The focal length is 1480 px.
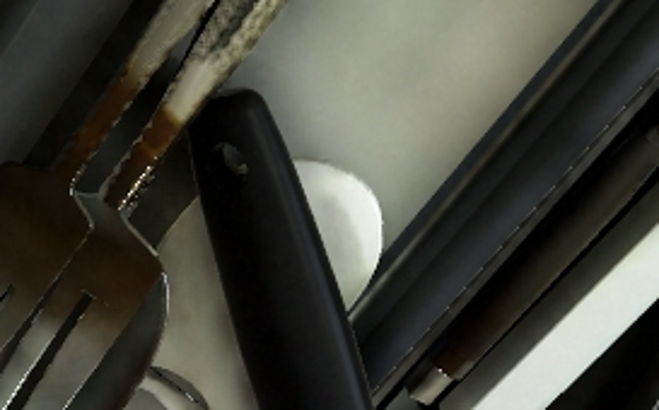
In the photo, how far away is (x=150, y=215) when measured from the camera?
0.348m

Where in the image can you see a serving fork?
(240, 13)

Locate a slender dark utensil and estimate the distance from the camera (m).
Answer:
[433, 375], 0.357 m

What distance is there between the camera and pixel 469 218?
342 mm

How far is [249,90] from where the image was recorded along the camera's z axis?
323 millimetres

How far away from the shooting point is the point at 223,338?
1.180ft

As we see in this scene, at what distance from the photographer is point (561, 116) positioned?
12.95 inches

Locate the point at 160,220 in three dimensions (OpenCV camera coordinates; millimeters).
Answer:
(-40, 4, 349)

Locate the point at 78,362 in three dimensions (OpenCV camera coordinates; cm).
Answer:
(-5.9, 3.7, 34.8)

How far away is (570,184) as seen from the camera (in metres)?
0.343

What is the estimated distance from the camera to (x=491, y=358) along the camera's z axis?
1.182 ft

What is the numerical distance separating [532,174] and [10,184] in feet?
0.384

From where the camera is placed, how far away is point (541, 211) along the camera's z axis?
0.345 meters

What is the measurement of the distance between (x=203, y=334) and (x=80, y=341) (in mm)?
30

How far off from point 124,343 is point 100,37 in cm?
7.6

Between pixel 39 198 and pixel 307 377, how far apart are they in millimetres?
73

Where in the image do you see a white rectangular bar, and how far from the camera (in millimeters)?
(626, 278), 338 millimeters
